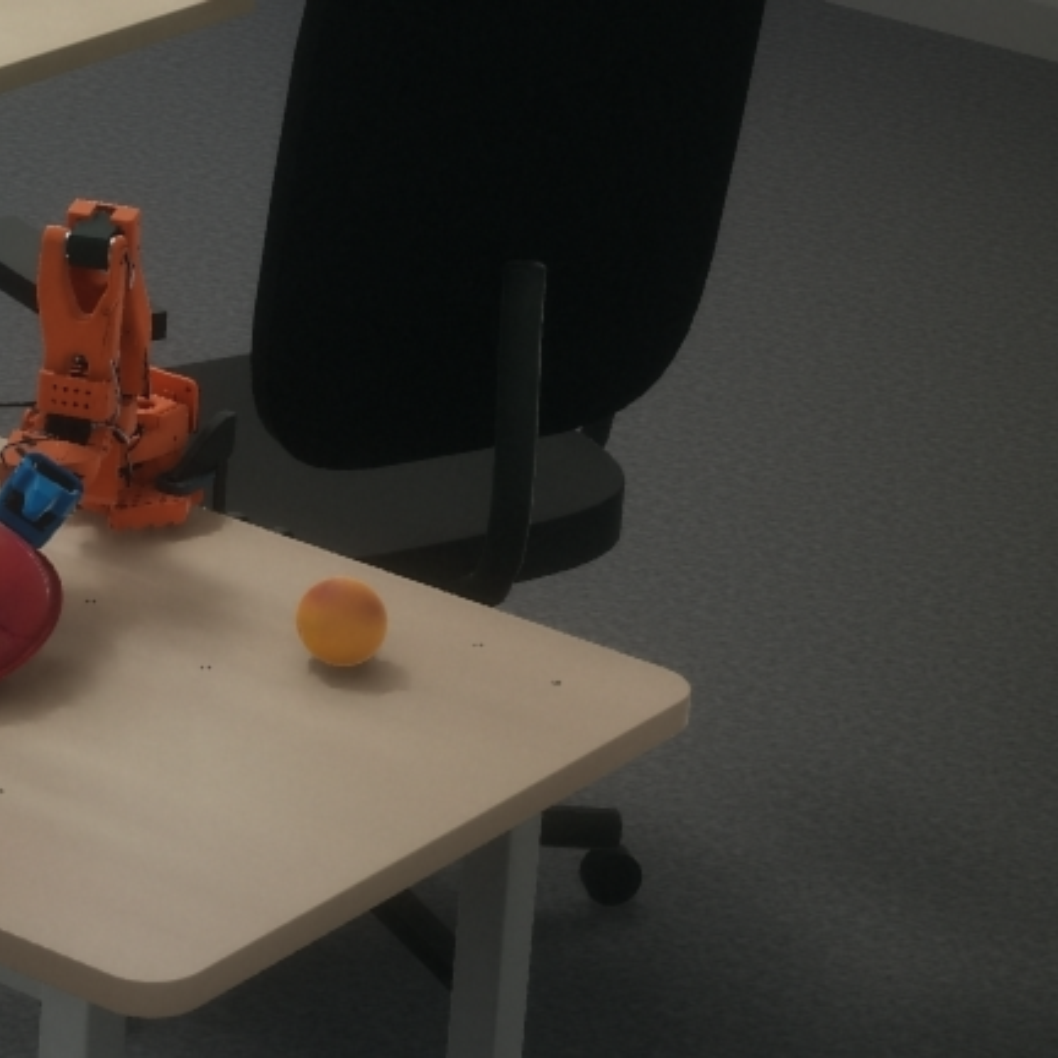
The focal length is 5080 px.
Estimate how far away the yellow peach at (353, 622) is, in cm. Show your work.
Actual span ≈ 6.3 cm
Edges: (296, 622), (386, 622)
Apparent span = 386 - 296 = 90 px
Depth = focal length · actual span / apparent span = 5080 · 6.3 / 90 = 355.6 cm
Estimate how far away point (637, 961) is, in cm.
474.0
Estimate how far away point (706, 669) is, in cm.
536.1
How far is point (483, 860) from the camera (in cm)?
354.1
